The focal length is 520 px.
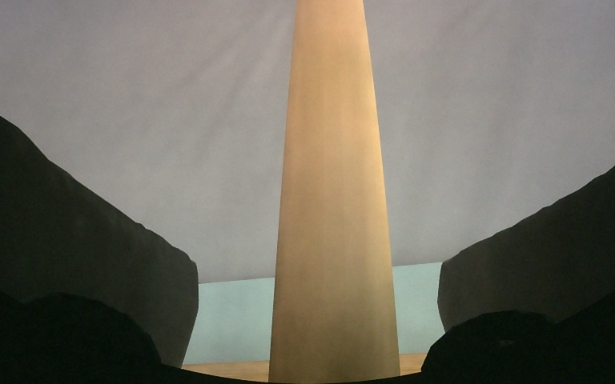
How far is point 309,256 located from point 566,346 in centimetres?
7.0

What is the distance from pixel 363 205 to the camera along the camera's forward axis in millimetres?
89

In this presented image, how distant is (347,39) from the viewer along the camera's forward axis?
0.10m

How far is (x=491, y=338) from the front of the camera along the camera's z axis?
0.060ft

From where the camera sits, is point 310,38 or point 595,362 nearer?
point 595,362

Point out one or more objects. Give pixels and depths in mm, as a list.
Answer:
- wide wooden hanger [328, 74]: 99 mm

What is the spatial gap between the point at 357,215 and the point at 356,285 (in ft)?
0.04

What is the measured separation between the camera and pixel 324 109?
9.5cm

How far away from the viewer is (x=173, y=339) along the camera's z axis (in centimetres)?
9.2

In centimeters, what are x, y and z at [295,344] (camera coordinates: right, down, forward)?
(-0.2, 2.4, 8.2)

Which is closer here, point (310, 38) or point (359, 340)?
point (359, 340)

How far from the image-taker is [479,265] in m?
0.09

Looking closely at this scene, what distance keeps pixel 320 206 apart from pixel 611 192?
1.85 inches

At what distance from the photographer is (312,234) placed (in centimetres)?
8.7

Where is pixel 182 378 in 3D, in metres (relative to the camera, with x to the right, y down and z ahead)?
(-0.004, 0.006, 0.017)

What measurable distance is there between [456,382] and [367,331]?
0.07 m

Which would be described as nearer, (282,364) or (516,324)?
(516,324)

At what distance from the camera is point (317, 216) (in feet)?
0.29
